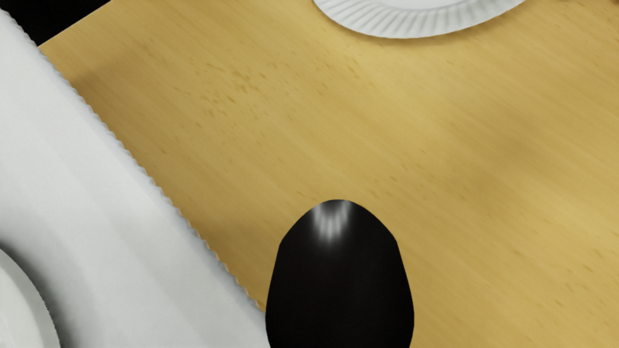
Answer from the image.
Input: how far away is the surface at (227, 225) from the camera in this shot
No need to be exact. Use a full sentence.
Output: Seen from the camera, the surface at (227, 225) lies at a depth of 0.43 m.
Input: Depth-wise, the surface at (252, 251) or the surface at (449, 48): which comes first? Use a full sentence.
Output: Of the surface at (252, 251) and the surface at (449, 48), the one in front from the camera's view is the surface at (252, 251).
Input: Depth estimate for the surface at (337, 190), please. No need to be exact. Use a full sentence.
Output: The picture puts the surface at (337, 190) at a depth of 0.44 m.
Input: Estimate the distance that separates the surface at (572, 262) and the surface at (227, 225). No need to be exact. Use a full sentence.
Output: Measured in 3D, the distance from the surface at (572, 262) to the surface at (227, 225) is 0.22 m.
Input: How much more remote from the camera is the surface at (67, 49) than the surface at (572, 262)? No need to be exact. Use a full sentence.
Output: Depth-wise, the surface at (67, 49) exceeds the surface at (572, 262) by 0.10 m.
